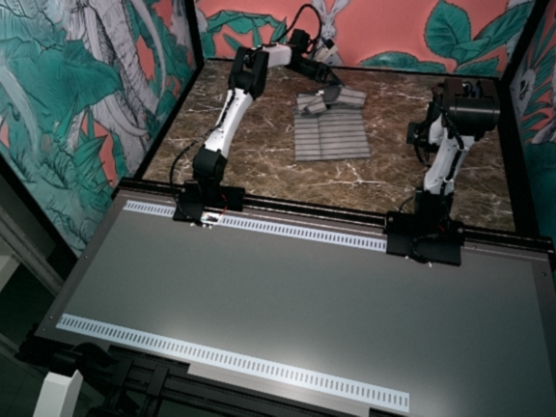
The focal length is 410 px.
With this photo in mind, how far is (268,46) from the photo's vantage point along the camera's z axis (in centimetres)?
122.1

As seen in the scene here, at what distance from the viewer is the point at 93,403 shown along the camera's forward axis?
5.254 feet

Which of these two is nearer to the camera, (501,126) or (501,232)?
(501,232)

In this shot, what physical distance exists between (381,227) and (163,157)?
0.741 m

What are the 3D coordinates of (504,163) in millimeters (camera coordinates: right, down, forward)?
(698, -139, 1330)

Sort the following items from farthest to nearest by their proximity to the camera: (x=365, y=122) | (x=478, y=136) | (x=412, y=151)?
1. (x=365, y=122)
2. (x=412, y=151)
3. (x=478, y=136)

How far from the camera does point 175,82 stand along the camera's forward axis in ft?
5.301

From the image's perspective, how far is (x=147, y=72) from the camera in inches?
54.62

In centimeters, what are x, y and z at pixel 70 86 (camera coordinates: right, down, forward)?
(-52.6, -31.1, 101.8)

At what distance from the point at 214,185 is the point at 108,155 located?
14.16 inches

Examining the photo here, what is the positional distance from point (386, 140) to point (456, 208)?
325 millimetres

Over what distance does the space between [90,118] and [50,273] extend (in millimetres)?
521

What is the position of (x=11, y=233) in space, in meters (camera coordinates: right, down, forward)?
(-0.731, 0.067, 1.086)

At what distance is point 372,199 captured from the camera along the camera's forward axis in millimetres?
1237

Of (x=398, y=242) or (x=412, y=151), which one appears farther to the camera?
(x=412, y=151)

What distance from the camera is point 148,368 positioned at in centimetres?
93.7

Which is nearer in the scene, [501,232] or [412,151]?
[501,232]

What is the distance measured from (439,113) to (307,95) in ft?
1.618

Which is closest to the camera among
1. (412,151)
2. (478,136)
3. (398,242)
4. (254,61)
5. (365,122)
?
(478,136)

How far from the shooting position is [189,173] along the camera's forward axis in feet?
4.361

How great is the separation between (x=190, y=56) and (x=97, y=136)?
72.8 centimetres

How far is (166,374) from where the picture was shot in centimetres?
91.7

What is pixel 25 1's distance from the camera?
0.840m
